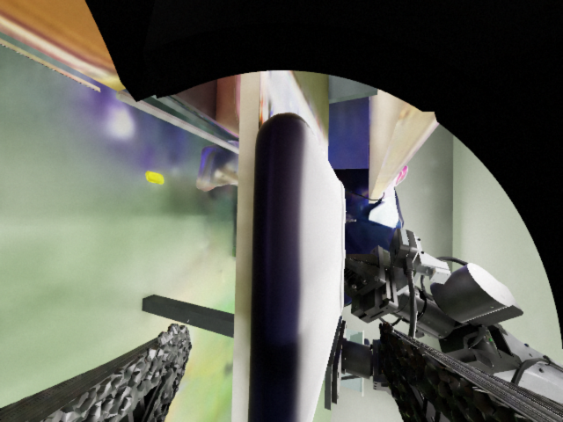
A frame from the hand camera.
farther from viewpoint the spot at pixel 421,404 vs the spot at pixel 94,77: spot at pixel 94,77
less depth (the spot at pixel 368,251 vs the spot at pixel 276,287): spot at pixel 276,287
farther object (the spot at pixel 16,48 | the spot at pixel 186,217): spot at pixel 186,217
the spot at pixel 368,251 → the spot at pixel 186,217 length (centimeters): 74
